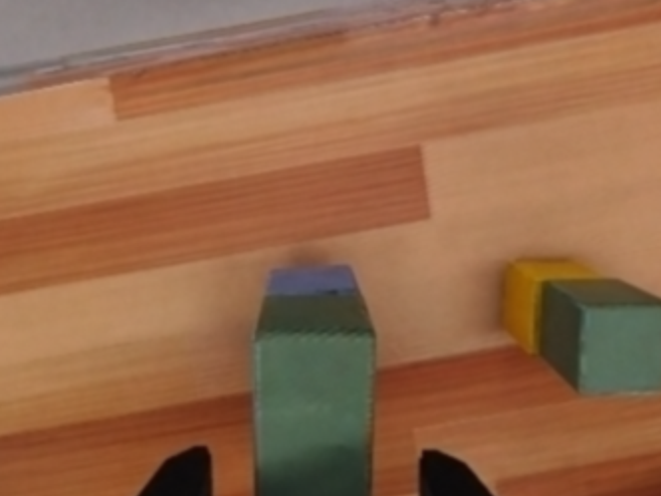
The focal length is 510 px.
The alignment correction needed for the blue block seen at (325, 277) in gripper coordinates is 0.4cm right and 4.6cm up.
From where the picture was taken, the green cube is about 15.8cm away.
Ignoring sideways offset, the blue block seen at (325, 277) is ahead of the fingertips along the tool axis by 3.6cm.
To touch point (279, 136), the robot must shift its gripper 1.2cm left, 9.1cm up and 8.2cm forward.
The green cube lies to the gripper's right.
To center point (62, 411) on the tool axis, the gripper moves 10.6cm left and 2.6cm down.
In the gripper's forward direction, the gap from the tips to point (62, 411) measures 8.2cm.
